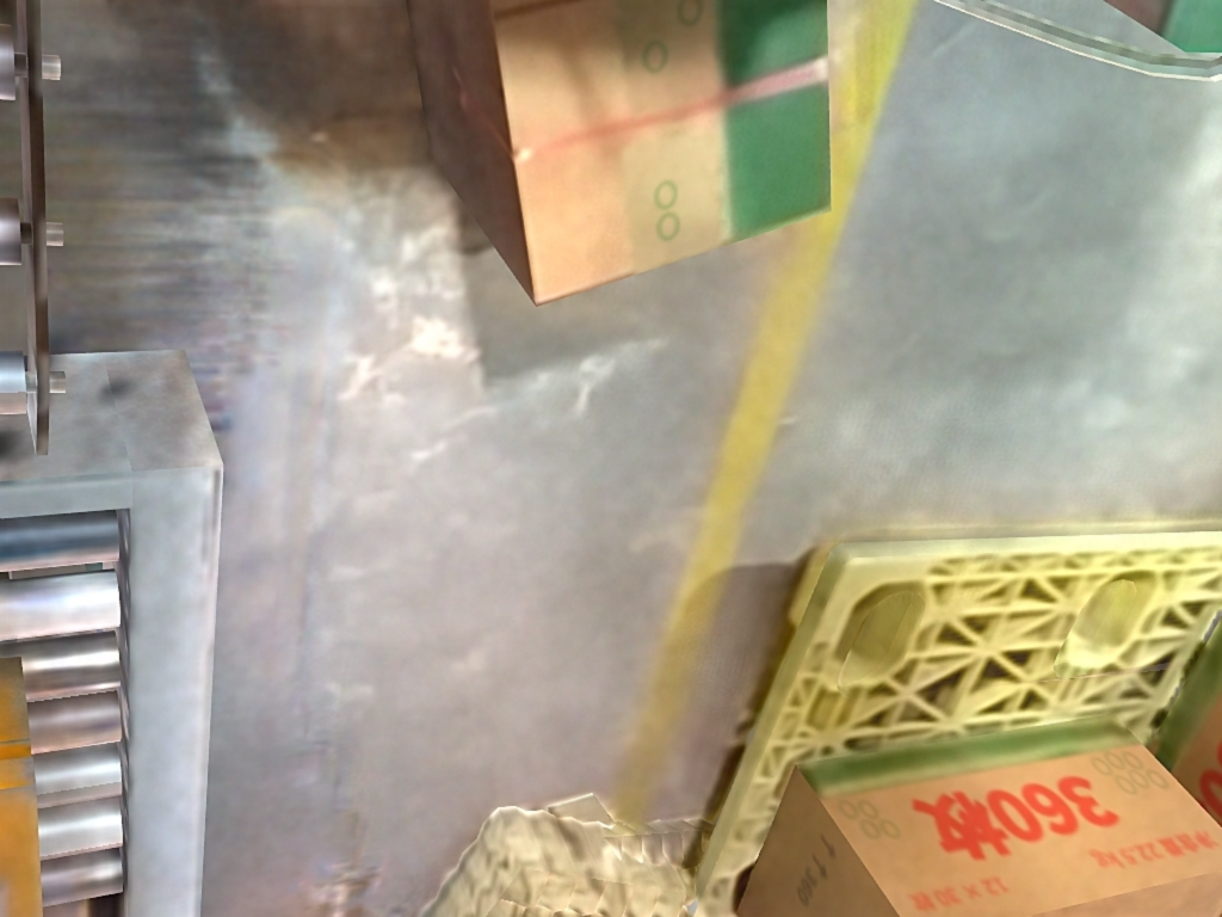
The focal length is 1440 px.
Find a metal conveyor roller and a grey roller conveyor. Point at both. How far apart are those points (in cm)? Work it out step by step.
Metal conveyor roller: at (30, 613), depth ≈ 66.7 cm
Grey roller conveyor: at (36, 376), depth ≈ 60.4 cm
Offset in the image plane ≈ 10.9 cm
Depth offset = 66.7 - 60.4 = 6.3 cm
Straight-line distance = √(offset in the image plane² + depth offset²) = √(10.9² + 6.3²) = 12.6 cm
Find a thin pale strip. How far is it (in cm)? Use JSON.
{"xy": [1049, 31], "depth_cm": 62.9}
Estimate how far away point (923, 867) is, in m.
1.919
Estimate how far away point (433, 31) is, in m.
1.249
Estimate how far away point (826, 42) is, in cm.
116.8
